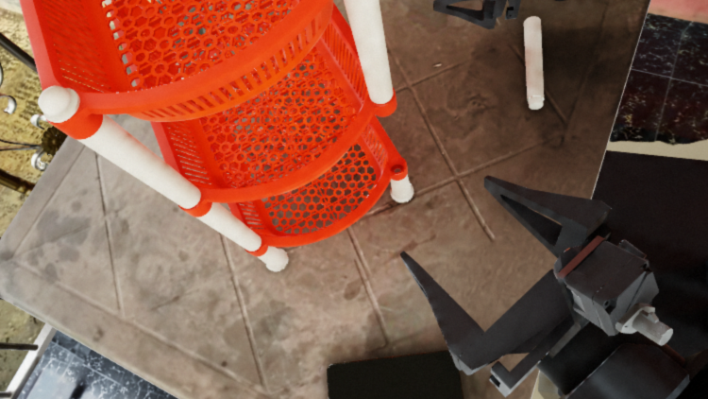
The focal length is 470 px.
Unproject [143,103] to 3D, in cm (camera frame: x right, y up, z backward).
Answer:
(-12.5, 5.7, -27.6)

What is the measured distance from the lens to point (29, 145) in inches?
40.60

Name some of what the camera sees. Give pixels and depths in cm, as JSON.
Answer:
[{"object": "white cylinder", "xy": [531, 58], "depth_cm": 67.8}]

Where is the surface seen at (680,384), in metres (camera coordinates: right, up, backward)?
(0.150, -0.085, -0.216)

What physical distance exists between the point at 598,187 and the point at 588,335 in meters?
0.922

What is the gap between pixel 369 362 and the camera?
58.1cm

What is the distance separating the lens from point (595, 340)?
237mm

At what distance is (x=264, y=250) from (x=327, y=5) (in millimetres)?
339

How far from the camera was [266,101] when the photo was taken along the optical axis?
0.525 metres

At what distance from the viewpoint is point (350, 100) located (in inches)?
19.83

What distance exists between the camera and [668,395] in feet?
0.702

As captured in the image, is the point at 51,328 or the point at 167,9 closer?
the point at 167,9

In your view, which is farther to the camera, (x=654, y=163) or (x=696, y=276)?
(x=654, y=163)

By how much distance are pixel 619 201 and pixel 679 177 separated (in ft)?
0.455

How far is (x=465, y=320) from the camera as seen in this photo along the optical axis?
25.4 centimetres

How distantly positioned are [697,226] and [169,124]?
3.447 feet

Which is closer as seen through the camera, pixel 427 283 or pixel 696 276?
pixel 427 283

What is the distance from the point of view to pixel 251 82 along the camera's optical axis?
0.313 meters
